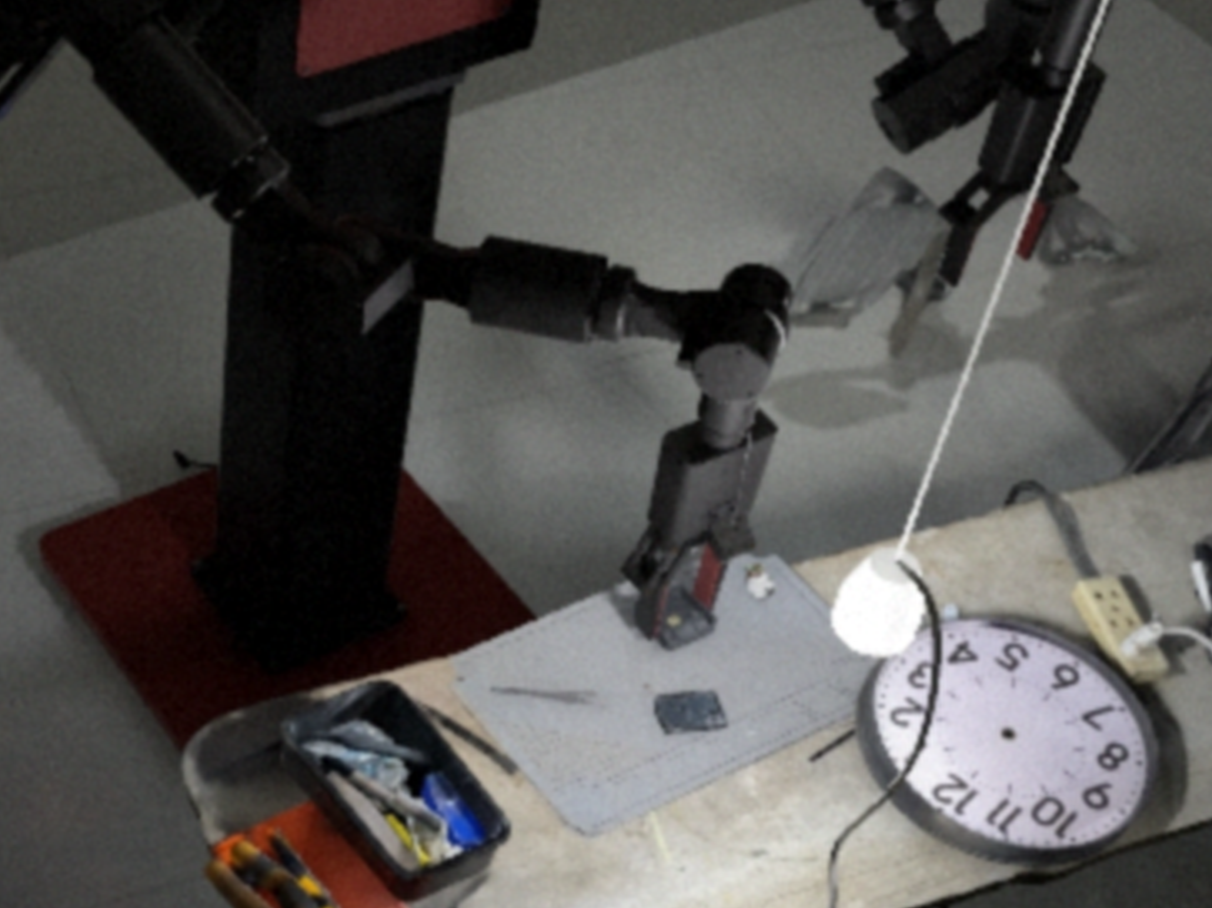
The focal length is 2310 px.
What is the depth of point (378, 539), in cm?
263.7
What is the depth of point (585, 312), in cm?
177.2
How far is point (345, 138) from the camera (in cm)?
215.4
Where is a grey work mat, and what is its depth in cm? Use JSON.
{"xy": [779, 699], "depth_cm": 204.1}
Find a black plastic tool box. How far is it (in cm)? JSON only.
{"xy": [352, 702], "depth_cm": 194.7}
